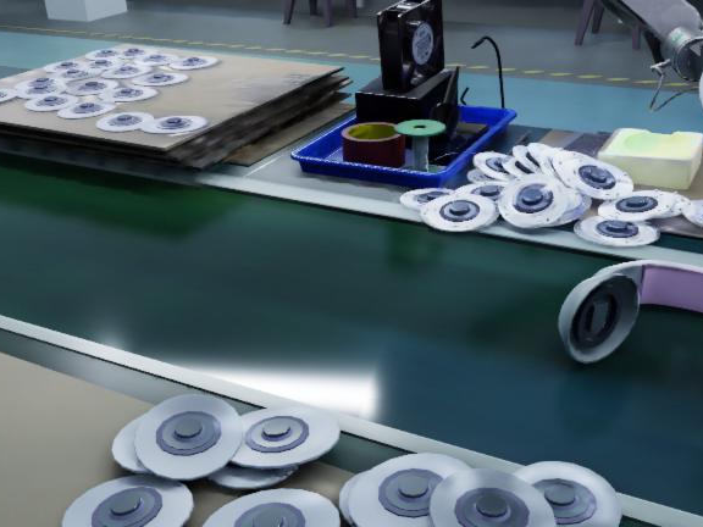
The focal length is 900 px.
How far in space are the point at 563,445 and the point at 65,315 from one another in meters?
0.534

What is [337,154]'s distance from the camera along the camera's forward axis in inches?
53.31

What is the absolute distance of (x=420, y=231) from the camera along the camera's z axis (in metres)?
1.096

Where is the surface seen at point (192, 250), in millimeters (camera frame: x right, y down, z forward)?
(-191, -15, 1079)

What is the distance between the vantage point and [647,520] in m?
0.616

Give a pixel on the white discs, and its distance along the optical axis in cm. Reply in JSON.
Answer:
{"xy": [177, 427], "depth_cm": 69.6}

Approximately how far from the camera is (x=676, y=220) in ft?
3.512

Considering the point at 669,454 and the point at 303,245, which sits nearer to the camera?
the point at 669,454

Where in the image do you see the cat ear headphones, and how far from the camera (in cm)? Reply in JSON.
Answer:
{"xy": [594, 338], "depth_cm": 81.0}

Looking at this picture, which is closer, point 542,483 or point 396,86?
point 542,483

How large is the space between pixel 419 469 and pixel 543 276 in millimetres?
381

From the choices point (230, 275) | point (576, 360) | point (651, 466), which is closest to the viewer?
point (651, 466)

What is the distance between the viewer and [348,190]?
1223mm

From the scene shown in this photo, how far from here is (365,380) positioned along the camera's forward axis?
806 millimetres

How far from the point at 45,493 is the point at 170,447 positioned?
97mm

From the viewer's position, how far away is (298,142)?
1427mm

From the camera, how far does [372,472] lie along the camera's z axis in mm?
655

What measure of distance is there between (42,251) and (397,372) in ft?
1.697

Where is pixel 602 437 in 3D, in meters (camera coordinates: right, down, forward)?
(0.201, 0.139, 0.712)
